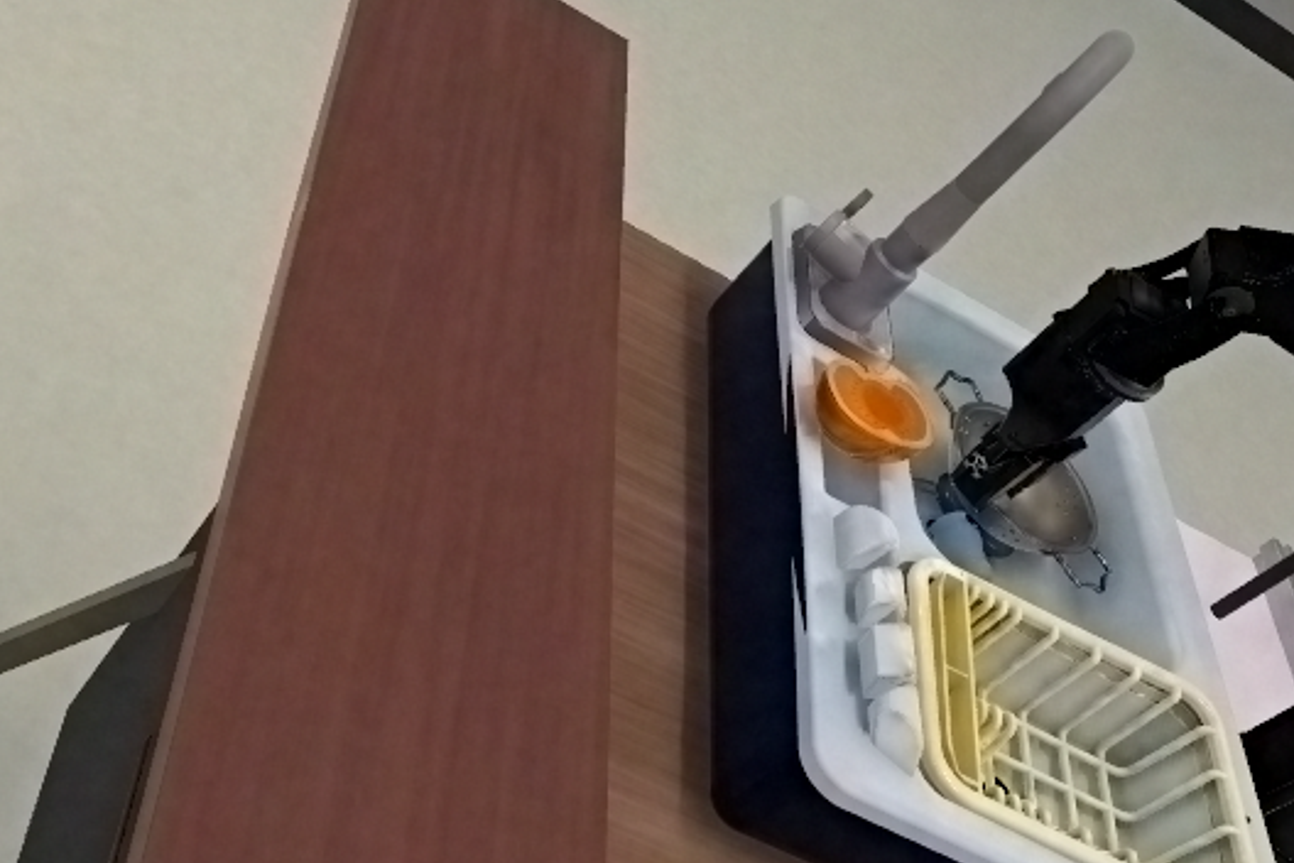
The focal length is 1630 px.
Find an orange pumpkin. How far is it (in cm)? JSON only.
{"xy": [895, 410], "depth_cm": 76.4}
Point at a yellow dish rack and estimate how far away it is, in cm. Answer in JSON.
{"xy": [969, 748], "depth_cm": 68.4}
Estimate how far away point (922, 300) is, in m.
0.910
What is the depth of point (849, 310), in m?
0.817
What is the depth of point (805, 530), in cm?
71.9
